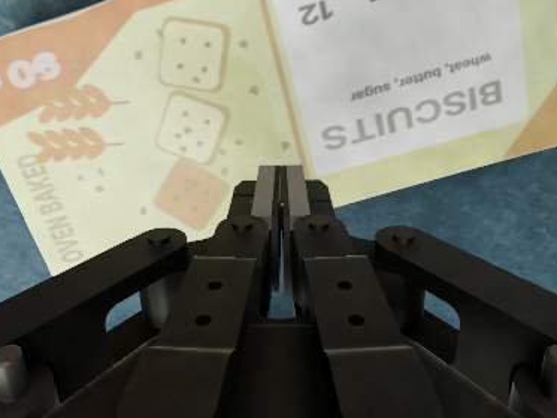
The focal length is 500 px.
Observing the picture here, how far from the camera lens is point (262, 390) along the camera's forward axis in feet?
0.249

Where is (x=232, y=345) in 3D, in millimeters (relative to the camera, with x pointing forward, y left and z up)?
(75, 7, -19)

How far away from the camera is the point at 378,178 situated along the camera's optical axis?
0.185m

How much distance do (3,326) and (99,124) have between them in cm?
10.3

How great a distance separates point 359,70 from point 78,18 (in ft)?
0.311

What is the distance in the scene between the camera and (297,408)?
0.073 metres

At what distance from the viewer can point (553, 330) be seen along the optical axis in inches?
3.34

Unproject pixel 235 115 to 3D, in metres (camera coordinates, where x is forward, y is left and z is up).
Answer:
(0.174, 0.015, 0.033)

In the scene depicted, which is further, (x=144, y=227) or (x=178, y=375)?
(x=144, y=227)

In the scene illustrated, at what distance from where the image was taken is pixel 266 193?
0.136 m

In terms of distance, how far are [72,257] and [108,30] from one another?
91mm

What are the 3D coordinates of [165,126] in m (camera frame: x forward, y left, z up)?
(0.176, 0.040, 0.029)

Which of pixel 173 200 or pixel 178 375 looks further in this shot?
pixel 173 200

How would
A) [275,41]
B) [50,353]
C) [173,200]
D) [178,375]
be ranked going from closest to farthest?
[178,375]
[50,353]
[275,41]
[173,200]

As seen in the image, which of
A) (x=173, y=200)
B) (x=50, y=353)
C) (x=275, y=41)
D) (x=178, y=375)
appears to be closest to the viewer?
(x=178, y=375)

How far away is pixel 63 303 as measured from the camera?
0.092 m

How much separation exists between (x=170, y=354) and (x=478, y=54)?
0.143 metres

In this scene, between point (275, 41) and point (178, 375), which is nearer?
point (178, 375)

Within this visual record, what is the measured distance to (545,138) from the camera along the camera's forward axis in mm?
177

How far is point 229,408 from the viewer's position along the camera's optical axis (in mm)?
71

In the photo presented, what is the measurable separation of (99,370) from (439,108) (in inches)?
5.23

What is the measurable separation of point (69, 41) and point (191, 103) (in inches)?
1.79

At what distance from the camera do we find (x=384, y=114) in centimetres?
17.4
